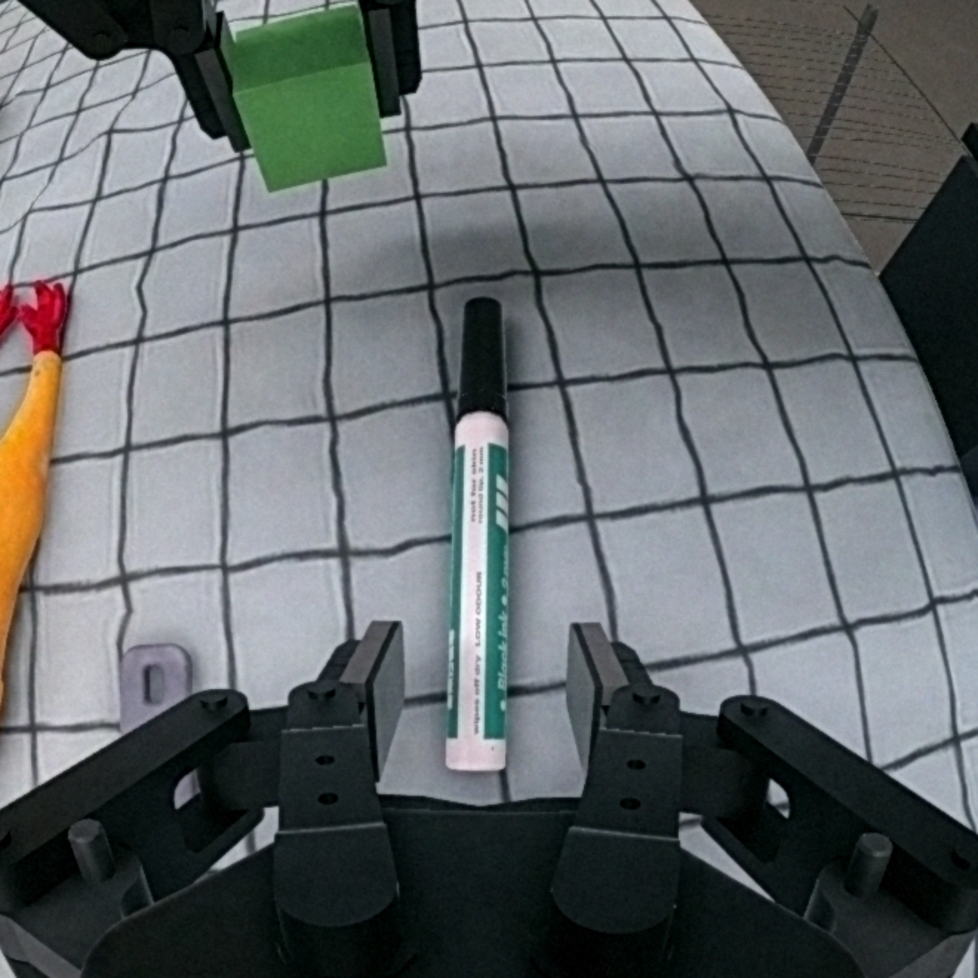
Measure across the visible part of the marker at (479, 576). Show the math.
True size ~ 10.2 cm
Opposite edges: (475, 770), (484, 412)
Size in pixels = sqrt((484 - 475)**2 + (770 - 412)**2) = 358 px
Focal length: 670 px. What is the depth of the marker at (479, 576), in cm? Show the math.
Depth = focal length * true size / size in pixels = 670 * 10.2 / 358 = 19.1 cm
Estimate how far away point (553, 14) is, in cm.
29.1
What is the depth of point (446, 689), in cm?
18.8
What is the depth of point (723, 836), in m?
0.10
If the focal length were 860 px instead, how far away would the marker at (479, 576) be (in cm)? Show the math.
Depth = focal length * true size / size in pixels = 860 * 10.2 / 358 = 24.5 cm
